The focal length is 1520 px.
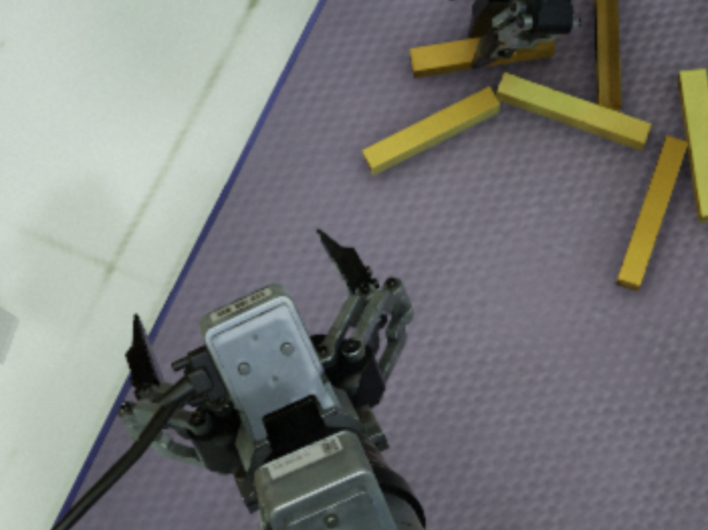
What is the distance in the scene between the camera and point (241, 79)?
108.3 centimetres

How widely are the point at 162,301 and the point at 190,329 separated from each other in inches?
1.20

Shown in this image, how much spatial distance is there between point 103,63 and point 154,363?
1.345ft

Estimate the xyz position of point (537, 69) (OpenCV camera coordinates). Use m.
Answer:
(0.127, -0.136, 1.063)

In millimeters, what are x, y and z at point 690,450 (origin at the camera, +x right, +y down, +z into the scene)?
(212, 116, 994)

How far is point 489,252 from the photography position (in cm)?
103.4

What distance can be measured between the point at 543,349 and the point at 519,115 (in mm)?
163

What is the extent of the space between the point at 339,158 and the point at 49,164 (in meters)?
0.21

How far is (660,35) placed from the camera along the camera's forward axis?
1062 mm

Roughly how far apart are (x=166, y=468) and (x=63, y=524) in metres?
0.41

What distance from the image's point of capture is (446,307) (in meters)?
1.03

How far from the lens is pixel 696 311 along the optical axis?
101.5cm

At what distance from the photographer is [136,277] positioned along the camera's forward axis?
1054 mm

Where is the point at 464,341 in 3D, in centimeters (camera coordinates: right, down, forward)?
(7.3, 5.0, 102.1)

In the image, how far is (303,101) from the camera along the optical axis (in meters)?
1.07

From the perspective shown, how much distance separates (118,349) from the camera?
3.422 feet

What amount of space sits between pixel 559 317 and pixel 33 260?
14.39 inches

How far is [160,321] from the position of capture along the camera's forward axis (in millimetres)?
1040
